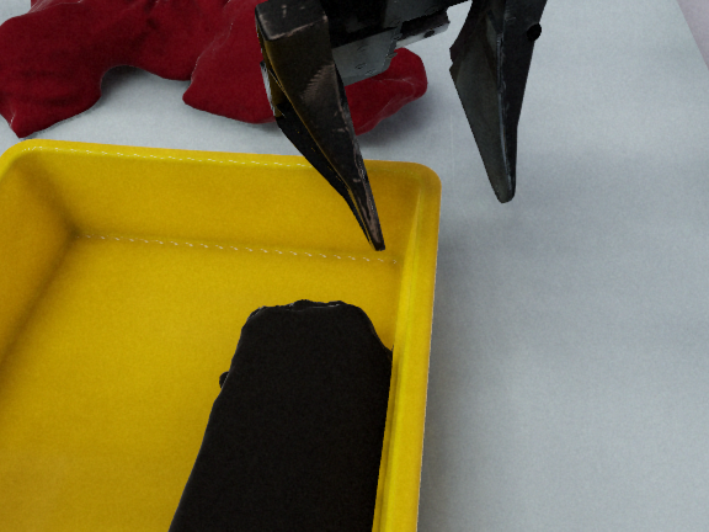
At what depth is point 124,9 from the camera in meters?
0.46

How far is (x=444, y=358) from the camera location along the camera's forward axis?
0.32m

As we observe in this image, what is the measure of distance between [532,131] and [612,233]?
0.10 m

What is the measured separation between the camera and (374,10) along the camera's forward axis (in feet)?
0.81

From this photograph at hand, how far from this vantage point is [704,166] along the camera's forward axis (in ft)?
1.29

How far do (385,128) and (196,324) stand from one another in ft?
0.66

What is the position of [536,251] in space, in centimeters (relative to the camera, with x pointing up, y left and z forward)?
(0.8, -10.8, 35.7)

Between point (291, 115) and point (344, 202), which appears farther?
point (344, 202)

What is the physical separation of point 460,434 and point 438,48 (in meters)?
0.33

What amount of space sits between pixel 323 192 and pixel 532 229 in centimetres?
13.5

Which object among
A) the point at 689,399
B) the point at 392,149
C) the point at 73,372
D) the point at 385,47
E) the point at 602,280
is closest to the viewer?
the point at 385,47

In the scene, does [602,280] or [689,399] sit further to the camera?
[602,280]

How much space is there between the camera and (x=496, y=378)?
307mm

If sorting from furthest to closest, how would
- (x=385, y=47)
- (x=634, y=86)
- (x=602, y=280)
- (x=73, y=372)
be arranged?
(x=634, y=86), (x=602, y=280), (x=73, y=372), (x=385, y=47)

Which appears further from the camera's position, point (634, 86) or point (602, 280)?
point (634, 86)

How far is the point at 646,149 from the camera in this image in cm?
40.7

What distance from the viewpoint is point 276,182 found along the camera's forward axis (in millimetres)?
326

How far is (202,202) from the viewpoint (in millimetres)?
344

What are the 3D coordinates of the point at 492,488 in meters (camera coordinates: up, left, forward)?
(-0.102, -0.063, 0.274)

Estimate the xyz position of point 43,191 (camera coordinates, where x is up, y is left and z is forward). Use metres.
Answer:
(0.045, 0.186, 0.351)

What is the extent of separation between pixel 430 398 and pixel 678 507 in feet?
0.39

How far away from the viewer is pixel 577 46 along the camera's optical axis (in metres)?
0.48

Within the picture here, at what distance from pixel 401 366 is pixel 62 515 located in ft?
0.57
